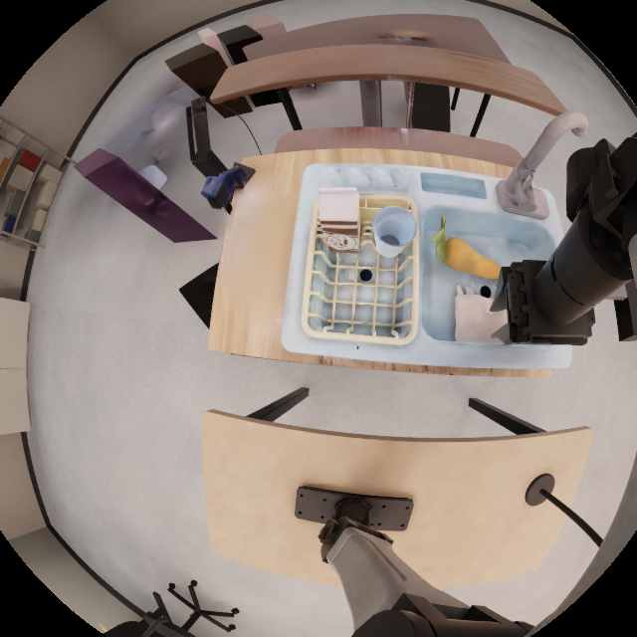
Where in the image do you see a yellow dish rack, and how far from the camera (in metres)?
(377, 201), 0.309 metres

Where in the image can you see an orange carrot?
[458,260]

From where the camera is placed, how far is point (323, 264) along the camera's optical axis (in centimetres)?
35.3

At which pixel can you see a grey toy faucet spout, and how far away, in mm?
(545,140), 155 mm

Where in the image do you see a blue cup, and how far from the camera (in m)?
(395, 238), 0.326 m

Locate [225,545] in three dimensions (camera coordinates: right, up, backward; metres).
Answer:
(-0.207, -0.507, -0.406)

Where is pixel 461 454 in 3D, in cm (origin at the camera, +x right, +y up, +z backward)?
(23.5, -22.4, -35.0)

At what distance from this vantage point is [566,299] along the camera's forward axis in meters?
0.134

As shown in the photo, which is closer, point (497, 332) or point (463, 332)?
point (497, 332)

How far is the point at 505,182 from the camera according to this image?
0.859ft

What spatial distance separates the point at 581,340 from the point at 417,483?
1.083 feet

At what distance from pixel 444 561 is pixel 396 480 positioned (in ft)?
0.818

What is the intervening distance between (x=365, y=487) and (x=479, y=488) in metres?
0.206

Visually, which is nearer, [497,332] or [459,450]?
[497,332]

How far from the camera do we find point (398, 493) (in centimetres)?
36.2

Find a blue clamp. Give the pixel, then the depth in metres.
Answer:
(211,190), 0.380 metres

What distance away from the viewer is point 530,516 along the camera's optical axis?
0.294 metres

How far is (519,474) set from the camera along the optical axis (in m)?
0.318

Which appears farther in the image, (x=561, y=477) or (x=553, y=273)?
(x=561, y=477)

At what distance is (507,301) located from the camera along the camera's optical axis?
212 millimetres

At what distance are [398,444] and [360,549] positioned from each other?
21.1 cm

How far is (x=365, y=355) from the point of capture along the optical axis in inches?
11.50
